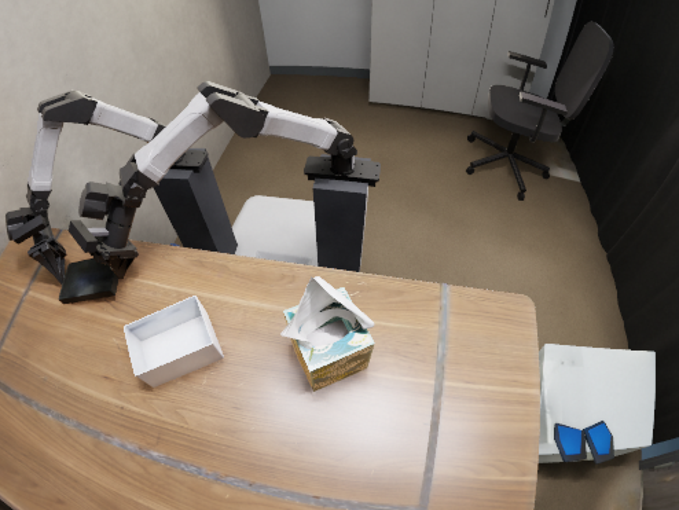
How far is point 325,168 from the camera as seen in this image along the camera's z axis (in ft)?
3.129

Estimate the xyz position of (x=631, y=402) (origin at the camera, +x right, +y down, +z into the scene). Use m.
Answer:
(1.218, 0.587, 1.105)

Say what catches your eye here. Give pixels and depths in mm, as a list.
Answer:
- black box lid [85,274]: 739 mm
- white tissue [308,318]: 579 mm
- white box [191,333]: 696 mm

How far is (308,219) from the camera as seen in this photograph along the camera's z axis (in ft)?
5.052

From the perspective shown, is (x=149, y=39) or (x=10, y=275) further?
(x=149, y=39)

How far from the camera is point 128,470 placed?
524mm

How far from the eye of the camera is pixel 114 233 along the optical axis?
0.654 m

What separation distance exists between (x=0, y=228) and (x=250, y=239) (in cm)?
96.1

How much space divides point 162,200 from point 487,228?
5.571 feet

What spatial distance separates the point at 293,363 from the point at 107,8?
1.493 m

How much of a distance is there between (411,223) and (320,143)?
4.227 feet

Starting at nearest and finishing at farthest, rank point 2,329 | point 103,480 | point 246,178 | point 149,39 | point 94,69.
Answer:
1. point 103,480
2. point 2,329
3. point 94,69
4. point 149,39
5. point 246,178

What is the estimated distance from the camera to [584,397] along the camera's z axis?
3.729ft

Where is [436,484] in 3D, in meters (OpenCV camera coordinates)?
(0.178, 0.394, 0.541)

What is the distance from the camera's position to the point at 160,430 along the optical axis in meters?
0.577

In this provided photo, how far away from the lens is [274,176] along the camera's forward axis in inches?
88.04

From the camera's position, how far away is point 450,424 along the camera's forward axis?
1.984ft

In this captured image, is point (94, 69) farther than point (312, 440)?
Yes
